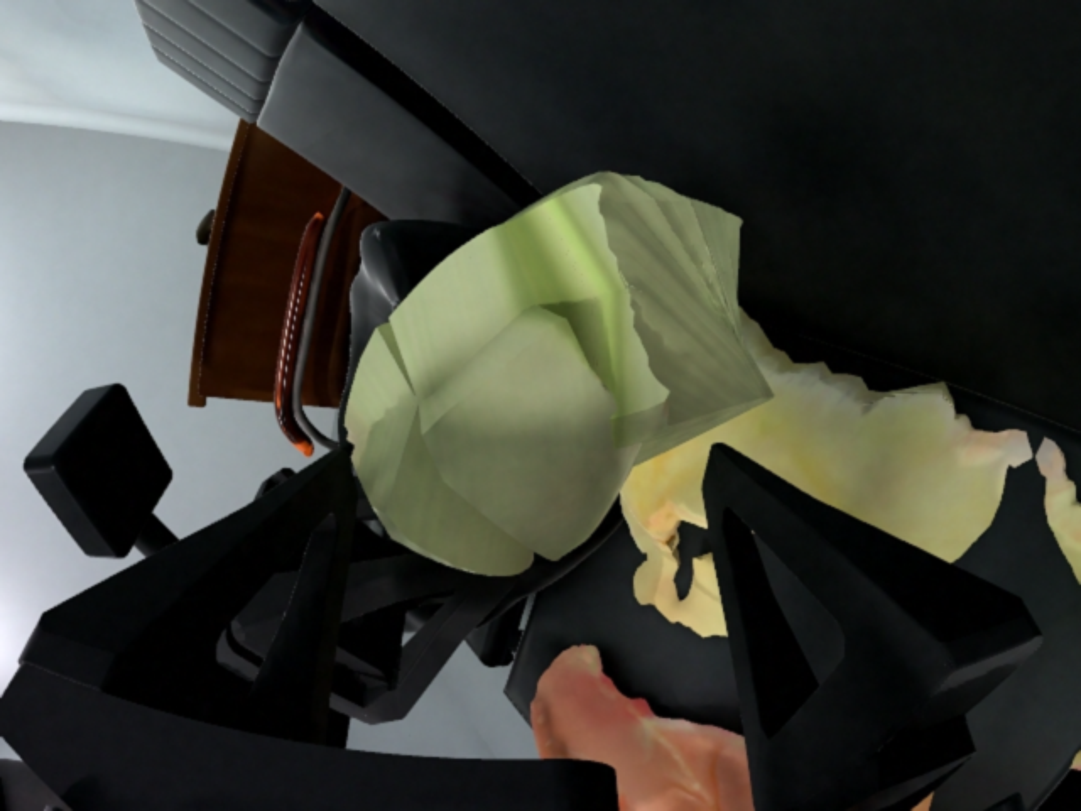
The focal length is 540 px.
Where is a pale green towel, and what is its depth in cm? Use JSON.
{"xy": [607, 321], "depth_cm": 10.5}
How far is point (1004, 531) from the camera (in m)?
0.210
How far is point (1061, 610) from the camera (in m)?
0.173
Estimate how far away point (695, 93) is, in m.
0.187
